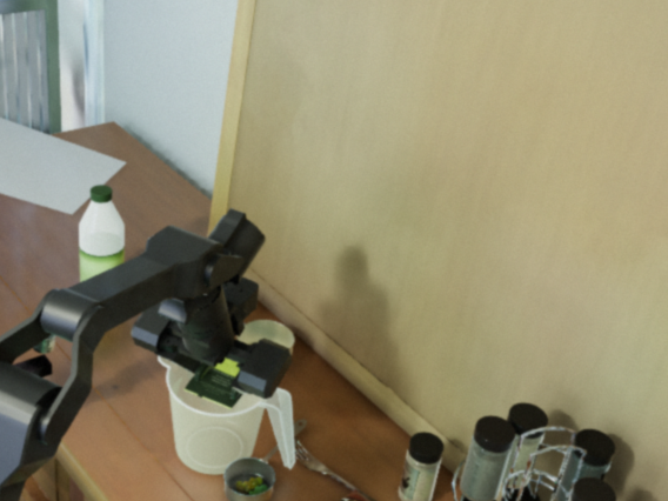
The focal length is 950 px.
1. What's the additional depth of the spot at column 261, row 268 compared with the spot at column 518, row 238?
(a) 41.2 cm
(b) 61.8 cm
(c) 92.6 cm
(a)
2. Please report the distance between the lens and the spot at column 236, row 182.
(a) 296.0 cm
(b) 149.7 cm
(b)
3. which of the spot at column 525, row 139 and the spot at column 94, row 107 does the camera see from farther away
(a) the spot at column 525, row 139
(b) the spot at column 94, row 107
(b)
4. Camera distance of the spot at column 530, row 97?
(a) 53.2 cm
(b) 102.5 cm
(b)
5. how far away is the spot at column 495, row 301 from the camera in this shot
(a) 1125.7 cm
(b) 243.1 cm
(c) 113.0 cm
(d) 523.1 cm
(c)
